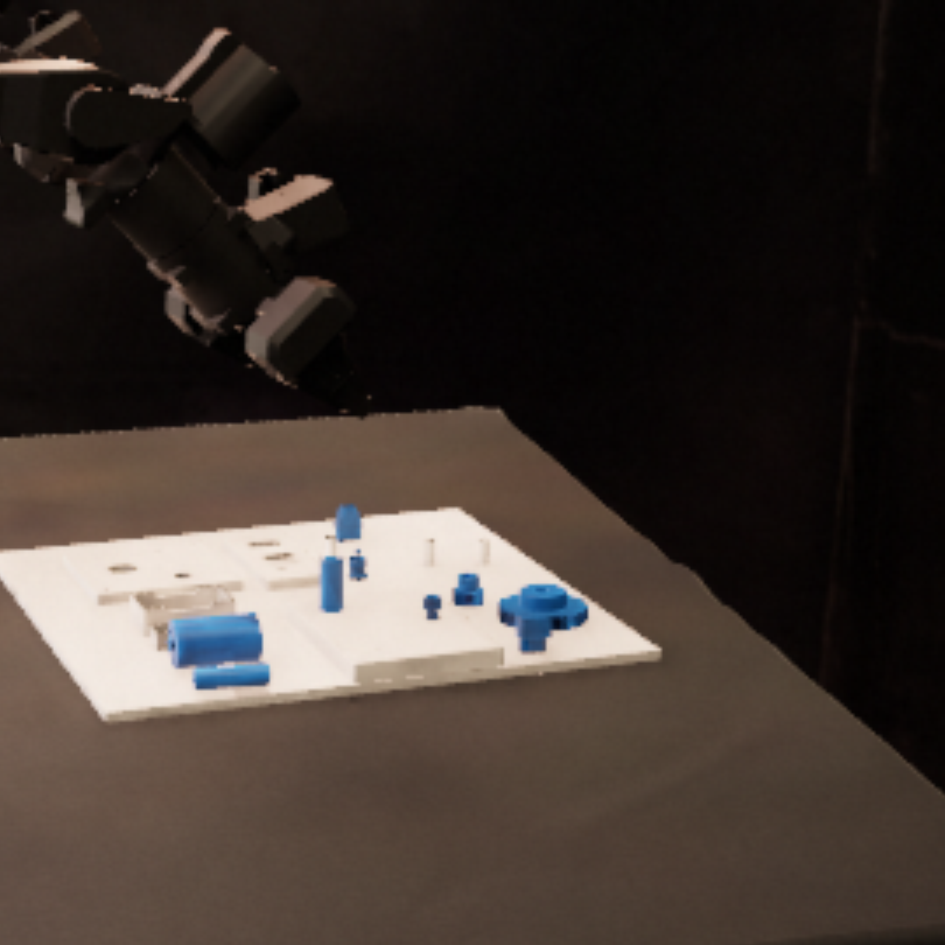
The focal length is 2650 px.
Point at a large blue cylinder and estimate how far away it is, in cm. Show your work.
Position in the image: (201, 638)
Opposite edges: (168, 644), (262, 636)
Span in the image = sqrt((262 - 168)^2 + (644 - 636)^2) = 94 px
Actual span ≈ 6.3 cm
Distance = focal length * actual span / span in the image = 2650 * 6.3 / 94 = 177.6 cm
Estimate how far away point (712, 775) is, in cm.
158.2
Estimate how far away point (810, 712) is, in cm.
168.1
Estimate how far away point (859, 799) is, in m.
1.538
